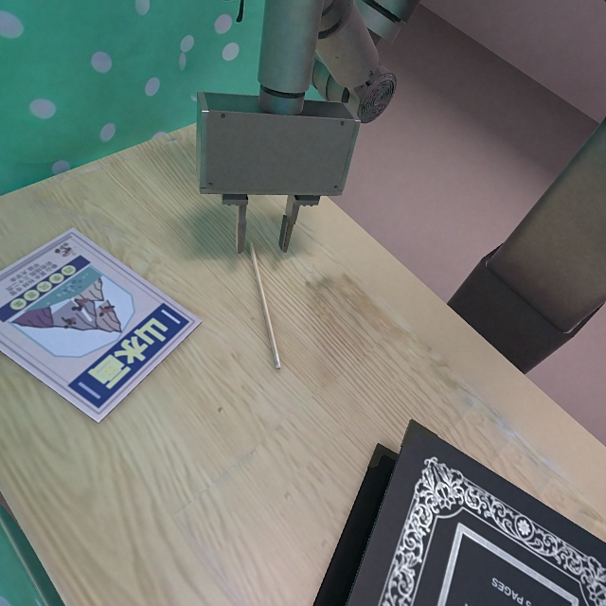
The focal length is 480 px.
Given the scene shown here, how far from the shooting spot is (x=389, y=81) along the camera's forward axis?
0.645 metres

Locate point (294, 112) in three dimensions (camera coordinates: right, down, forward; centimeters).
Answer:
(-0.7, -17.6, 44.0)

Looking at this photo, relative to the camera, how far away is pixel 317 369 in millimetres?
540

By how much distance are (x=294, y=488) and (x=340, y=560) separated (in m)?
0.074

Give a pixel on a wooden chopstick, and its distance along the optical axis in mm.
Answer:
(271, 340), 543 mm

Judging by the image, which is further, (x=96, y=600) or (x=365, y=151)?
(x=365, y=151)

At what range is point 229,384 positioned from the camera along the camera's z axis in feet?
1.668

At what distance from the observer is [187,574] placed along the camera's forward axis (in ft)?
1.322

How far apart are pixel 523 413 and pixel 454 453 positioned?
0.595 ft

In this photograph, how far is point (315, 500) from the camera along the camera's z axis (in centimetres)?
45.8

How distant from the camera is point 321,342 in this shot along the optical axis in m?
0.563

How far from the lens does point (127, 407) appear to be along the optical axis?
0.473m

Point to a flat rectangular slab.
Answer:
(98, 325)

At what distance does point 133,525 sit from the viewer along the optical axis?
1.362ft

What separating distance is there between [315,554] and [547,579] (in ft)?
0.642

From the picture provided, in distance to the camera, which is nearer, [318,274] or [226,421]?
[226,421]

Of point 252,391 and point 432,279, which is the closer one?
point 252,391

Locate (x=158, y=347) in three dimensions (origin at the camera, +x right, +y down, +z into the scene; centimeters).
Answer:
(-15.5, 4.7, 51.2)

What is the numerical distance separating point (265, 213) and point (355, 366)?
0.835 ft
